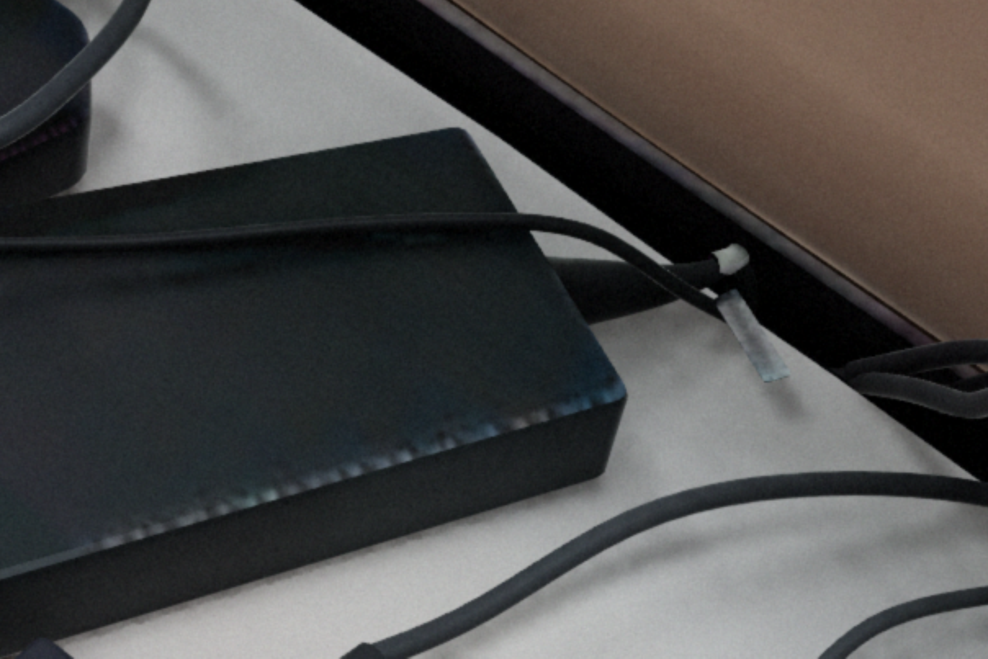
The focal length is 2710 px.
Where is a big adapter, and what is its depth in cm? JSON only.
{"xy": [275, 445], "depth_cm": 54.7}
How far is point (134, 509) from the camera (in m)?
0.532
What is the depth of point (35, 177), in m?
0.616
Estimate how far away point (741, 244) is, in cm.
63.2
